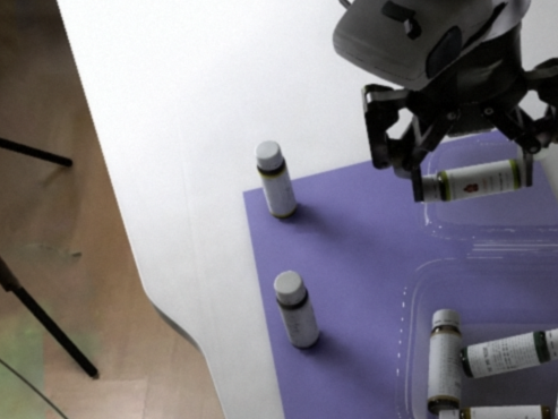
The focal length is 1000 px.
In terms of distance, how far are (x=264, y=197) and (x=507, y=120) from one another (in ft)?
0.89

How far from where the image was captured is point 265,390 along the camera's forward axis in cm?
76.3

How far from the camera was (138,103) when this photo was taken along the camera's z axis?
98.0 centimetres

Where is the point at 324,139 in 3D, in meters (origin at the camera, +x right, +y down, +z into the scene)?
(0.041, -0.063, 0.910)

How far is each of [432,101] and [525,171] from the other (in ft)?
0.34

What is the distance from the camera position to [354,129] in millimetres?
911

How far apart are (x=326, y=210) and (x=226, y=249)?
9.0cm

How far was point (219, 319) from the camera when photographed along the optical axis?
0.81m

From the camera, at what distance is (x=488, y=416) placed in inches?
26.97

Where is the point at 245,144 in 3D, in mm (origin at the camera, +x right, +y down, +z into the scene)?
(-30, -59, 923)

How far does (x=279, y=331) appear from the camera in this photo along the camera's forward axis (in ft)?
2.60

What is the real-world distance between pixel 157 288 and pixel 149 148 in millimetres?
157

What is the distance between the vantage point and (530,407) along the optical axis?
0.69 meters

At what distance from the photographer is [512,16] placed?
0.58 m

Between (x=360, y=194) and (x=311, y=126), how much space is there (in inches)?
3.83

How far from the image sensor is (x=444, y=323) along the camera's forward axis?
735 mm

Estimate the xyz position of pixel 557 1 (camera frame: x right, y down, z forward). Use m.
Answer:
(0.275, -0.206, 0.971)
